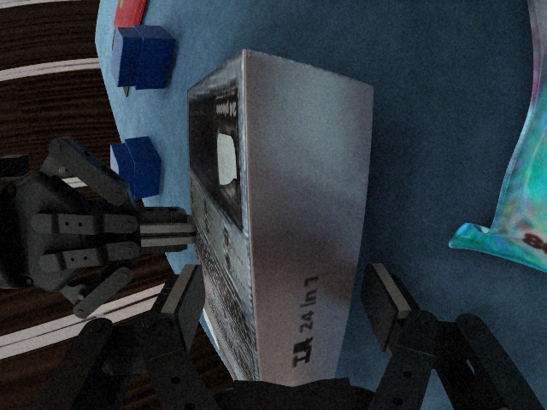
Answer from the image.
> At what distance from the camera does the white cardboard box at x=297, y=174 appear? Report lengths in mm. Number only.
82
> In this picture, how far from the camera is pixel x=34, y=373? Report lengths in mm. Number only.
385
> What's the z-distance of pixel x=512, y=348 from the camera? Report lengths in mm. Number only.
84
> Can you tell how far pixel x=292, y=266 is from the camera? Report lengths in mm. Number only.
91
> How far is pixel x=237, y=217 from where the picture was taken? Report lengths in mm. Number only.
89
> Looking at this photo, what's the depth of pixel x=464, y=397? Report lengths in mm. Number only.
61
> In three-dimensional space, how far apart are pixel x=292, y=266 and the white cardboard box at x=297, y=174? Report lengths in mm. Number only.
31
